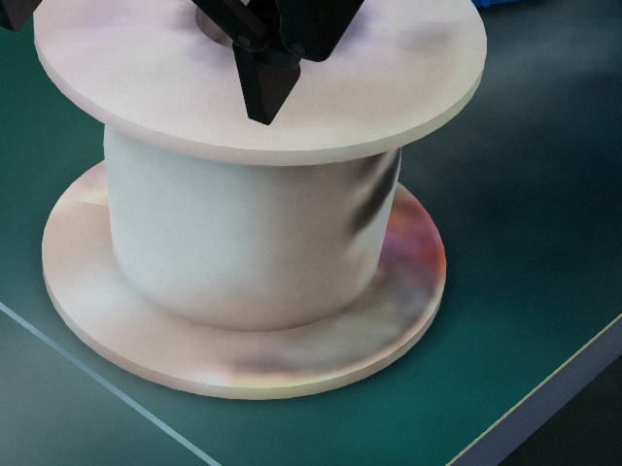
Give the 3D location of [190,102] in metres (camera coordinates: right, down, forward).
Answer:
(-0.040, -0.043, 0.506)

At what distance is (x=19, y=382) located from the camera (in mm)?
557

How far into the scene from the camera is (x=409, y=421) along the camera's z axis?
1.830 ft

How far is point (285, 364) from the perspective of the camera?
565 mm

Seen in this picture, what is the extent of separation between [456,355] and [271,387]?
0.254ft

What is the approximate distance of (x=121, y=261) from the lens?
59.0 centimetres

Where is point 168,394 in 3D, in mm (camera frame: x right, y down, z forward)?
(-52, 59, 558)

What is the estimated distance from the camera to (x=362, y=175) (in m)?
0.55

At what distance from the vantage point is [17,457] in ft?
1.73

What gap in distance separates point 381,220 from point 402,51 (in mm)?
70

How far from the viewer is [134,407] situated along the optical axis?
0.55 meters

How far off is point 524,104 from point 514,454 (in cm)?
86.6

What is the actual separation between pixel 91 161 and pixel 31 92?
0.198ft

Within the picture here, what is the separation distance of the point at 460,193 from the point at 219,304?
0.492 ft

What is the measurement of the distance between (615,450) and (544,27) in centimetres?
85.8

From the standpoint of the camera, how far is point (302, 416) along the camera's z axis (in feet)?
1.82

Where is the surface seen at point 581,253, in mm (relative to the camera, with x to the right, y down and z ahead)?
(114, 9, 643)

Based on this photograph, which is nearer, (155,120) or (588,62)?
(155,120)

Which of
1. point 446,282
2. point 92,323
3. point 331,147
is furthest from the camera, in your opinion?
point 446,282

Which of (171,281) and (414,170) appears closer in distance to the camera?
(171,281)

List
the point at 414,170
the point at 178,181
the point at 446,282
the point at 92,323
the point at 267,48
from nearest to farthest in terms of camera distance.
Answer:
the point at 267,48
the point at 178,181
the point at 92,323
the point at 446,282
the point at 414,170

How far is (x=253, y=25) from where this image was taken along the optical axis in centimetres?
41.1

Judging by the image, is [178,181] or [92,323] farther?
[92,323]
